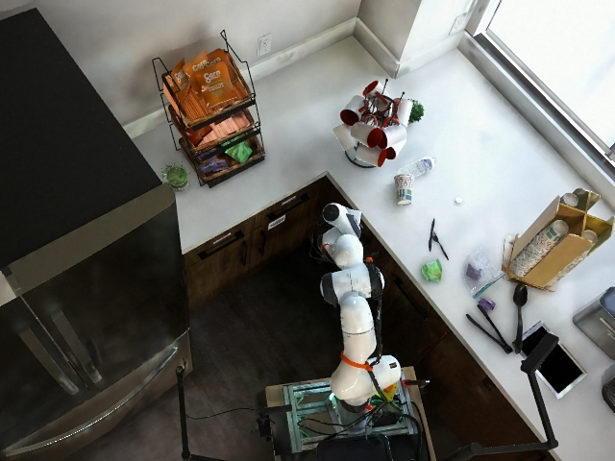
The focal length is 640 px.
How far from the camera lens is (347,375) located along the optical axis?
2.173 metres

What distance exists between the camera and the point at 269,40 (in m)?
2.922

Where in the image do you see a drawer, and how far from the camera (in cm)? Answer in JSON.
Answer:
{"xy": [302, 193], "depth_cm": 294.3}

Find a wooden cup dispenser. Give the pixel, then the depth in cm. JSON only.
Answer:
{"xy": [574, 217], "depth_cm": 243.7}

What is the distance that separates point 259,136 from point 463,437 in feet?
5.671

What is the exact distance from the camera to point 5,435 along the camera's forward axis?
2.246 metres

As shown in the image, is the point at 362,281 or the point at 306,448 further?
the point at 306,448

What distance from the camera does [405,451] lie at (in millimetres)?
2501

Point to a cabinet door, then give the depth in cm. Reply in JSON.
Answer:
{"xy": [267, 243], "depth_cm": 319.1}

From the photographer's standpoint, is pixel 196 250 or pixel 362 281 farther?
pixel 196 250

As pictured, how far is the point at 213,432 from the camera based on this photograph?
3151 millimetres

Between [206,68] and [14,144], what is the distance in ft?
3.146

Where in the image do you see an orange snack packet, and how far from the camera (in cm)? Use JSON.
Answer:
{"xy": [218, 73], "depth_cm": 254.8}

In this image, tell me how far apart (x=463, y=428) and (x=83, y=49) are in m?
2.334

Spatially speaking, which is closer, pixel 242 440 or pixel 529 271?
pixel 529 271

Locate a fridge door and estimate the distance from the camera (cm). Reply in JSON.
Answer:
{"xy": [120, 315], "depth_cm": 201.6}

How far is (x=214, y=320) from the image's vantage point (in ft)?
11.191

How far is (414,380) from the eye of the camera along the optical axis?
2585mm

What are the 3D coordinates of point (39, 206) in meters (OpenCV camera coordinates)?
(-0.697, -0.061, 1.678)

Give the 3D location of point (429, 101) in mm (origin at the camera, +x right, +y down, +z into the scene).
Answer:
(596, -633, 3159)

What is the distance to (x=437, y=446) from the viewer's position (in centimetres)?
325.7

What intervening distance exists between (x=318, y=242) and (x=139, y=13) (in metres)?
1.080
